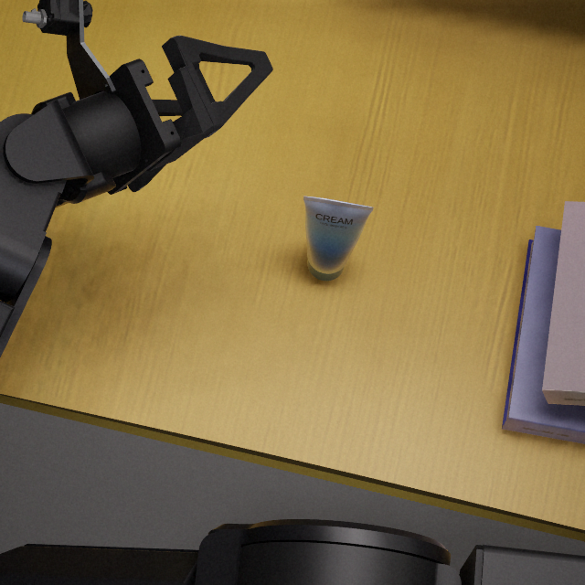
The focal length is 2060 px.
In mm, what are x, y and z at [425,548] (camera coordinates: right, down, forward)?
(73, 142, 1137)

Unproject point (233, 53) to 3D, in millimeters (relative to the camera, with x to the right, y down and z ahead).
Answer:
(-40, -160, 1379)

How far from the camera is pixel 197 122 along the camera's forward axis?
52.65 inches

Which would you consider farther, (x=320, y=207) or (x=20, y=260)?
(x=320, y=207)

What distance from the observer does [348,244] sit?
1.611 m

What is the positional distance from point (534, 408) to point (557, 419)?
0.065ft

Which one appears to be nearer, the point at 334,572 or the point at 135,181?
the point at 334,572

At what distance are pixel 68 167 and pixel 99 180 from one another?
3.7 centimetres

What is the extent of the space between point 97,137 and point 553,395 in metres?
0.431

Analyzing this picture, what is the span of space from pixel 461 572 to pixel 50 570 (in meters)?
0.239

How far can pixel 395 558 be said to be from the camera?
112.3 centimetres

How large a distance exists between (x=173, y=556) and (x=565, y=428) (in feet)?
1.690

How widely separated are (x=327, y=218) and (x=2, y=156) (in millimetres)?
341

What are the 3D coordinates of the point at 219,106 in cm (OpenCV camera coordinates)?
(-4.8, -12.2, 134.8)

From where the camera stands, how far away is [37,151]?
131.8 centimetres

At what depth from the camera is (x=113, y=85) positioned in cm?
137.1

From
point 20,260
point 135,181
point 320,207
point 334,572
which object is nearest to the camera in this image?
point 334,572

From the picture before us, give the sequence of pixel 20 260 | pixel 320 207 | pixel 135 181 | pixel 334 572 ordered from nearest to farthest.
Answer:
pixel 334 572 < pixel 20 260 < pixel 135 181 < pixel 320 207

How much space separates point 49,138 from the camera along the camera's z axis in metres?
1.324

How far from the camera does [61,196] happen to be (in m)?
1.378

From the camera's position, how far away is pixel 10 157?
1.308 m

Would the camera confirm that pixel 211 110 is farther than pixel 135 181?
No

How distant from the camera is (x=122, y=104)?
1367 millimetres
